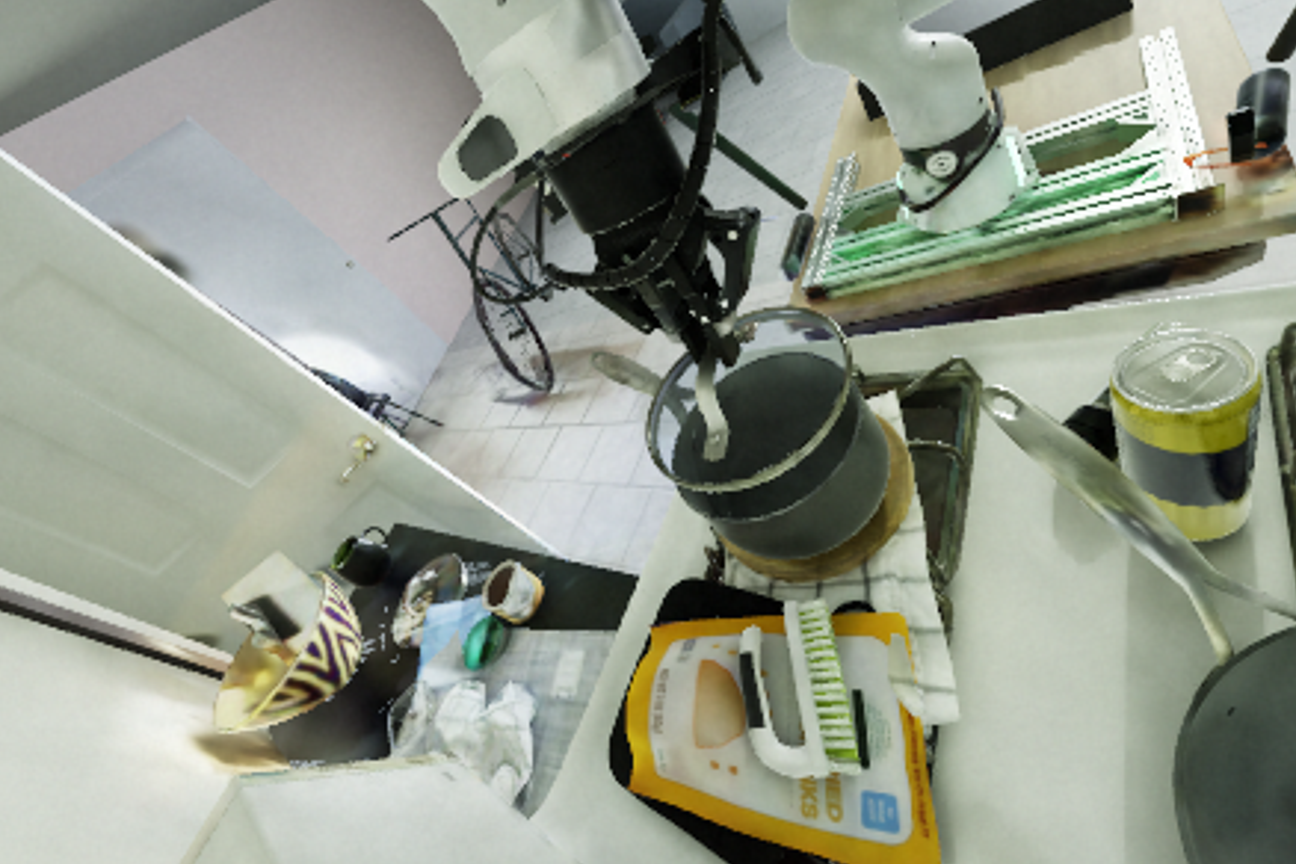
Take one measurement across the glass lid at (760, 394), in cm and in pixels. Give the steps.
Actual span ~ 16.0 cm
Edge pixels: (656, 464), (845, 338)
Span in pixels = sqrt((845 - 656)**2 + (464 - 338)**2) = 227 px
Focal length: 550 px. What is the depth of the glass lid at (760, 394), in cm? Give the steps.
Depth = focal length * actual span / span in pixels = 550 * 16.0 / 227 = 38.8 cm
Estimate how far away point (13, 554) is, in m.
1.21
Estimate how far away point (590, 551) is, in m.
2.00
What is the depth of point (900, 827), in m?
0.32
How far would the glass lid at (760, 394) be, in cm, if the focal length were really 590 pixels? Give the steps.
Depth = focal length * actual span / span in pixels = 590 * 16.0 / 227 = 41.6 cm
